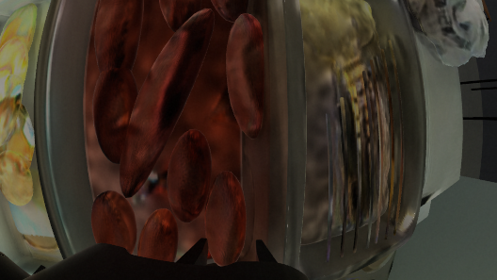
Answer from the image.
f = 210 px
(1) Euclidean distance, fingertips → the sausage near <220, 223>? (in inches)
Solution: 0.6 inches.
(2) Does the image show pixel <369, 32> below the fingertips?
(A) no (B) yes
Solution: A
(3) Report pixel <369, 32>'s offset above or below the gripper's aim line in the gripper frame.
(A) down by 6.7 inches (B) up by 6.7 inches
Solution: B
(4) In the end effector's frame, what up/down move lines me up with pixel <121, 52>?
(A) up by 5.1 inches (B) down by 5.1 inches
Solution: A
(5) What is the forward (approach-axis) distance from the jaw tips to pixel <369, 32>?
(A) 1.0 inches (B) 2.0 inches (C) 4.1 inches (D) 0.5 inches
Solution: C
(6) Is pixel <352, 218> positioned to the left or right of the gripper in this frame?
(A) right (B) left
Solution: A
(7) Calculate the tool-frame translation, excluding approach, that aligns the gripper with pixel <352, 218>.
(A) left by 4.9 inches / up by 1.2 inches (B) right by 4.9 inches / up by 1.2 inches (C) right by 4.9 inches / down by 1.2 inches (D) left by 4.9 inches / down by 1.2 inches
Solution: C
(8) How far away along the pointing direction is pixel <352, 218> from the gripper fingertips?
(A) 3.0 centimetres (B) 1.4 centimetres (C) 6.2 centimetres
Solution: C
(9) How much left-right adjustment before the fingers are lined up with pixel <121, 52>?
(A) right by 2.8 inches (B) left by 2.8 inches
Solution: B
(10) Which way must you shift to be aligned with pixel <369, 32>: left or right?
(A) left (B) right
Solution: B
